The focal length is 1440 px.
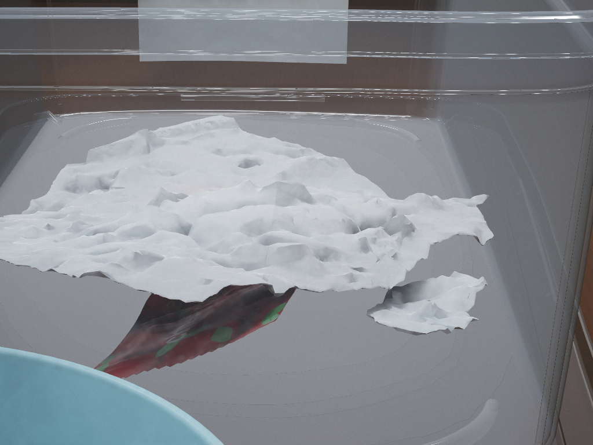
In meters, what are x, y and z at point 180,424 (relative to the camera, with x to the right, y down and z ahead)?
(-0.014, 0.025, 0.178)

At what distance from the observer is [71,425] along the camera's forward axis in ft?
0.634

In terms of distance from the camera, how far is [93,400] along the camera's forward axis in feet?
0.626

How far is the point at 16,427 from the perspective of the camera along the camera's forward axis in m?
0.198

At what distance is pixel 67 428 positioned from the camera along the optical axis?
0.636 ft

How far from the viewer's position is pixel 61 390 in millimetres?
194

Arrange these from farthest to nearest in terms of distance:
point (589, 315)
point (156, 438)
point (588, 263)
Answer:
point (588, 263), point (589, 315), point (156, 438)

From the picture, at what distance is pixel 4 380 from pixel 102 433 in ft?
0.058

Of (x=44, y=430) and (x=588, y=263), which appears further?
(x=588, y=263)

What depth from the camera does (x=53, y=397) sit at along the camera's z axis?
19.5cm

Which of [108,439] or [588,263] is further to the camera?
[588,263]

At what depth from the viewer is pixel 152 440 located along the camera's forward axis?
183 mm

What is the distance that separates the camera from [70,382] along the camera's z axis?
19.3cm

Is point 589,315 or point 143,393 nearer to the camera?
point 143,393

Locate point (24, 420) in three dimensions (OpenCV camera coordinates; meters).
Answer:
(-0.037, 0.027, 0.197)

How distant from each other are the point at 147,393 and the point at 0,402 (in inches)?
1.03

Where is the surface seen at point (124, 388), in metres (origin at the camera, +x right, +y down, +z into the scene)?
(-0.022, 0.022, 0.187)

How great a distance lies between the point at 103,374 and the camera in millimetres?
190

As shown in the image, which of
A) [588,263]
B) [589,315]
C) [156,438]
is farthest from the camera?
[588,263]
